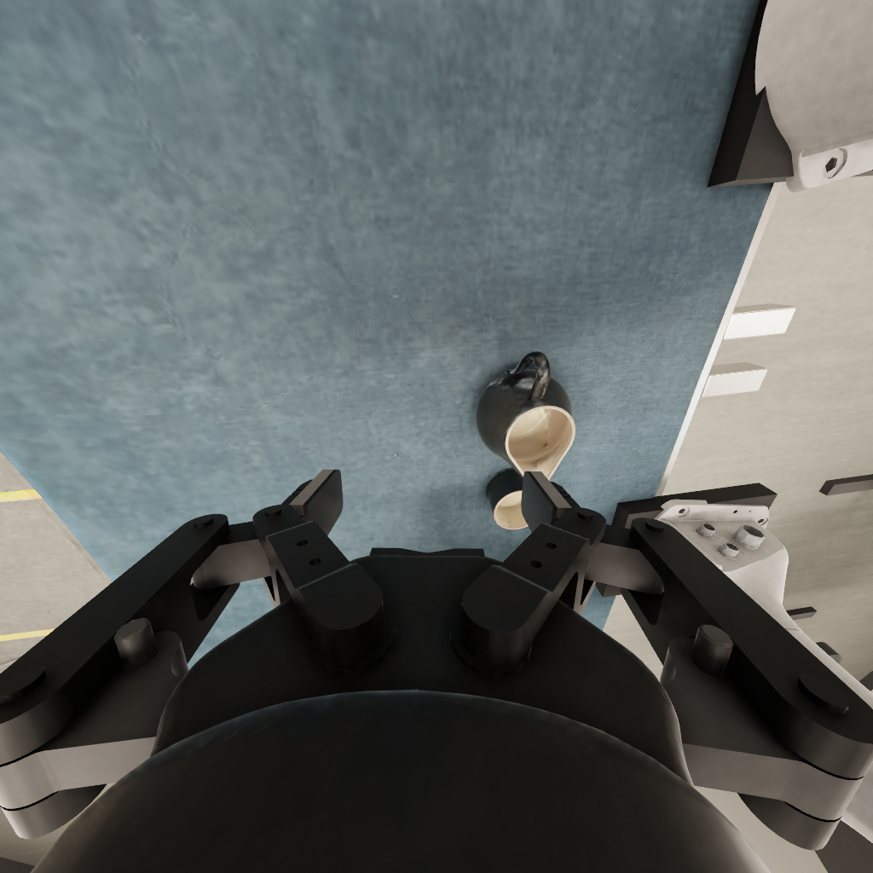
- Give the distance from the end effector fingertips to the black pitcher.
1. 35.4 centimeters
2. 20.8 centimeters
3. 60.3 centimeters
- 2. 20.8 centimeters
- Robot self-check: advance 20 centimeters in gripper direction; still short of the spot at (123, 31)?
1. No
2. Yes
- 1. No
- Measure the sideways offset of the spot at (173, 275) from the jaws.
1. left by 20.0 centimeters
2. right by 20.0 centimeters
- 1. left by 20.0 centimeters
- In which direction and by how much should the end effector translate sideways to align with the spot at (205, 318)?
1. left by 18.7 centimeters
2. right by 18.7 centimeters
- 1. left by 18.7 centimeters
- Find the gripper displacement, left-right and up-down in the camera view, that aligns it with the spot at (123, 31).
1. left by 17.9 centimeters; up by 24.0 centimeters
2. left by 17.9 centimeters; down by 24.0 centimeters
3. right by 17.9 centimeters; up by 24.0 centimeters
4. right by 17.9 centimeters; down by 24.0 centimeters
- 1. left by 17.9 centimeters; up by 24.0 centimeters
- How far is the spot at (205, 318) from the tool's pointing line, up or down, in the wrist camera image?
1. down by 8.8 centimeters
2. up by 8.8 centimeters
- 2. up by 8.8 centimeters
